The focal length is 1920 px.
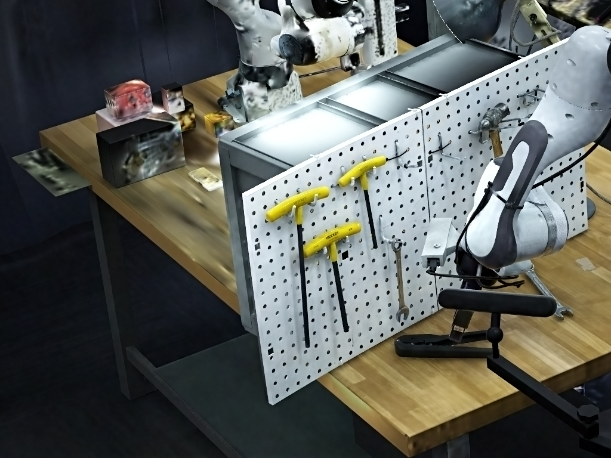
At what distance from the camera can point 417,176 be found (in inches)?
133.07

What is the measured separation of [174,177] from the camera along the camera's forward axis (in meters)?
4.119

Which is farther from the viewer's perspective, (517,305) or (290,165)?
(290,165)

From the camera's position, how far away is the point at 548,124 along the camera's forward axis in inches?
118.41

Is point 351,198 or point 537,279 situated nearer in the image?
point 351,198

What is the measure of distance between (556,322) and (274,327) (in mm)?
542

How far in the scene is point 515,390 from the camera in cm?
326.9

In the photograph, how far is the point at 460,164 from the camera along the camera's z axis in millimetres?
3450

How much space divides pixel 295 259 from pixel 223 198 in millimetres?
797

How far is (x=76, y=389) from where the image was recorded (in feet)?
15.742

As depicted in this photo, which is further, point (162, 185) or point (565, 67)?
point (162, 185)

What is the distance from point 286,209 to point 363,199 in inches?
8.57

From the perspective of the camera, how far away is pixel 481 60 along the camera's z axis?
3552 millimetres

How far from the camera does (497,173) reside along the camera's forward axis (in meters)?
3.066

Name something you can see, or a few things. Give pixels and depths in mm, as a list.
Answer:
- wrench [403,309]: 3402 mm
- hammer [497,114]: 3414 mm

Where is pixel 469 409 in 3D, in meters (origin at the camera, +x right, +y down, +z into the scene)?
(0.276, 0.305, 3.231)

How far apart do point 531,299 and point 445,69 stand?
0.827m

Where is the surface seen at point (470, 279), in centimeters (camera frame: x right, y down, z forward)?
(28.0, 8.6, 326.2)
